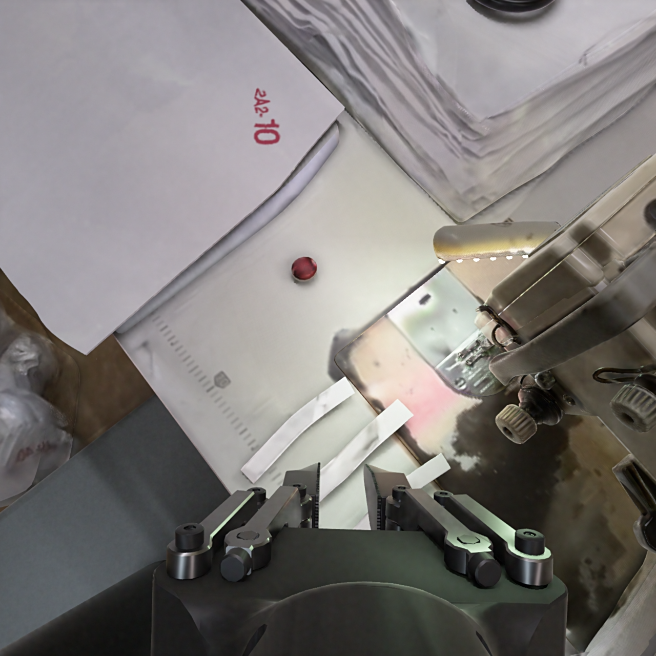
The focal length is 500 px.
**Find the gripper displacement, left-right and up-down in the camera view, that aligns it with point (250, 5).**
Left by 75 millimetres, up by 349 millimetres

**Find the gripper displacement, left-right and up-down in the camera view, that aligns it with the red bobbin.**
Left by 20 millimetres, up by 107 millimetres

**Find the gripper displacement, left-right and up-down in the camera view, that aligns it with the rounded elongated bar.**
Right by 99 millimetres, up by 113 millimetres

**Find the gripper displacement, left-right and up-down in the camera view, that aligns it with point (460, 119).**
Right by 94 millimetres, up by 217 millimetres

**Find the gripper displacement, left-right and up-down in the camera view, that aligns it with point (477, 283).**
Right by 113 millimetres, up by 96 millimetres

